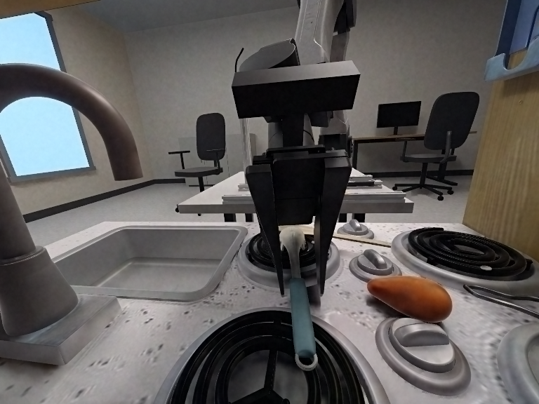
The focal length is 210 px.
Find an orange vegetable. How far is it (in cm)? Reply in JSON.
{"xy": [436, 302], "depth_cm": 15.3}
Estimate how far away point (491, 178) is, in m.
0.286
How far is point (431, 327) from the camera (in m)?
0.139
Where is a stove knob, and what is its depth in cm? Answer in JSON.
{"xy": [432, 355], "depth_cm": 13.1}
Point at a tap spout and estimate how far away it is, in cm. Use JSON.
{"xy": [102, 116], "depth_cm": 14.1}
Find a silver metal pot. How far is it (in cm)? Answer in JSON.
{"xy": [475, 287], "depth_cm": 14.0}
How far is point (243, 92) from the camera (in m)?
0.152
